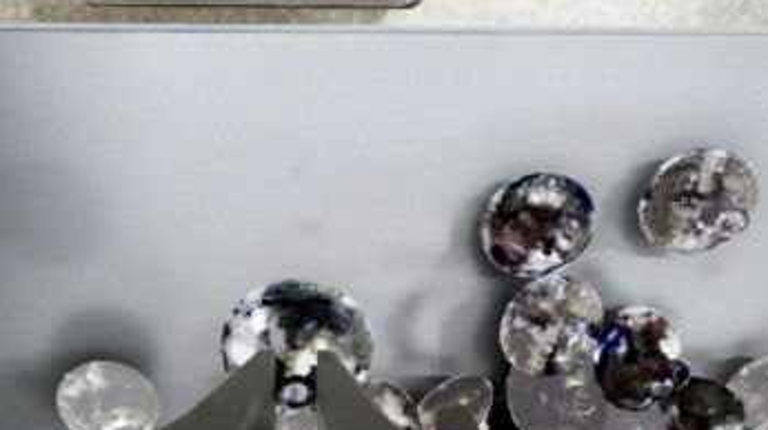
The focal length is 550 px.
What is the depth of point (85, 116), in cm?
14.1
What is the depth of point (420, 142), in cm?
14.4
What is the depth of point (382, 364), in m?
0.17
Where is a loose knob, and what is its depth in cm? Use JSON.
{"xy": [558, 222], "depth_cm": 13.8}
